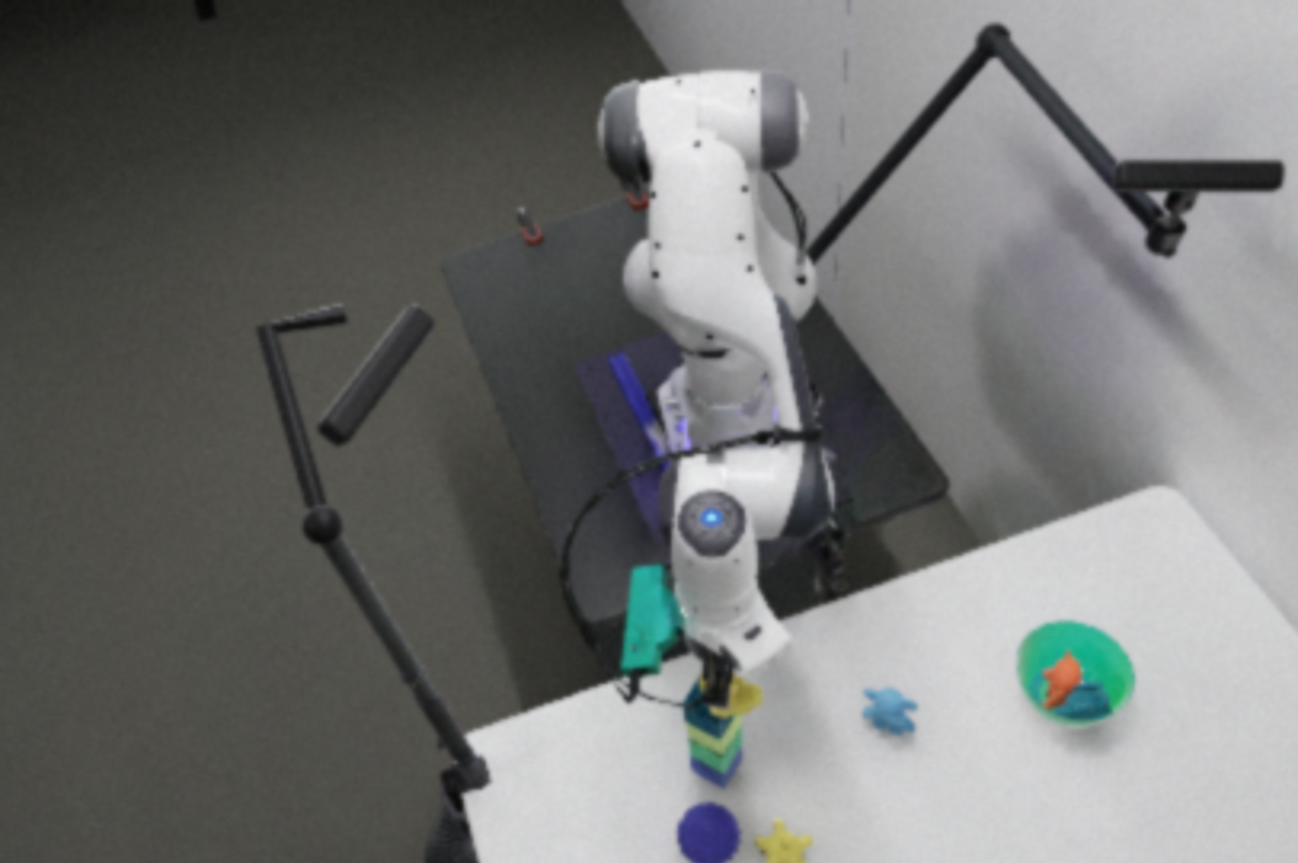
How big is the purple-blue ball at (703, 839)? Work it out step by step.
Real span ≈ 8.2 cm
Edges: (687, 856), (732, 811)
Span in the image = √((732 − 687)² + (856 − 811)²) = 64 px
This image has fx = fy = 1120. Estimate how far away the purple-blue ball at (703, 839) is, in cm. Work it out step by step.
Distance from the camera = focal length × real span / span in the image = 1120 × 8.2 / 64 = 143.5 cm
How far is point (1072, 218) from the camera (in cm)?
181.3
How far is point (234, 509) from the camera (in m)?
2.969
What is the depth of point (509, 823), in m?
1.587
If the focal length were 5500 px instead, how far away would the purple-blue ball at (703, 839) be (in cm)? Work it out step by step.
Distance from the camera = focal length × real span / span in the image = 5500 × 8.2 / 64 = 704.7 cm
